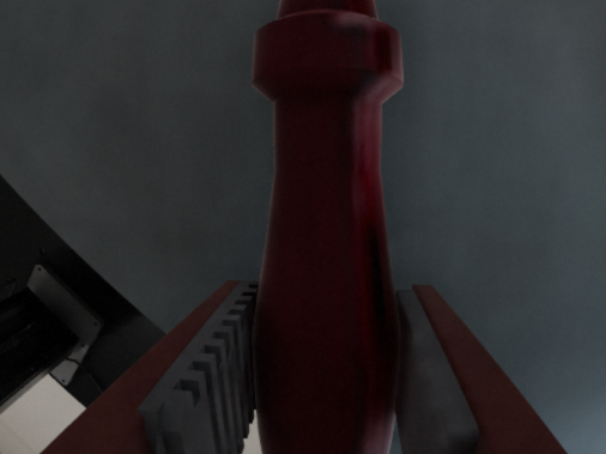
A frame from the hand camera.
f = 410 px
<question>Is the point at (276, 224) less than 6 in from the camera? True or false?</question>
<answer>True</answer>
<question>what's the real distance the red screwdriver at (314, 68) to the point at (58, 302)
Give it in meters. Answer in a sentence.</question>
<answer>As the crow flies, the red screwdriver at (314, 68) to the point at (58, 302) is 0.751 m.</answer>
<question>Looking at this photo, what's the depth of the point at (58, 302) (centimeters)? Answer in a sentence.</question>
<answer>The estimated depth of the point at (58, 302) from the camera is 63.9 cm.</answer>
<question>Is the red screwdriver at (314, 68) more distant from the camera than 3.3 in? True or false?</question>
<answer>False</answer>
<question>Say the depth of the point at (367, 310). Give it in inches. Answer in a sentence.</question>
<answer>Measured from the camera, the point at (367, 310) is 2.1 in away.</answer>
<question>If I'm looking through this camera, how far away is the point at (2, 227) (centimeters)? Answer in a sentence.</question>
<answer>Measured from the camera, the point at (2, 227) is 64.3 cm away.</answer>
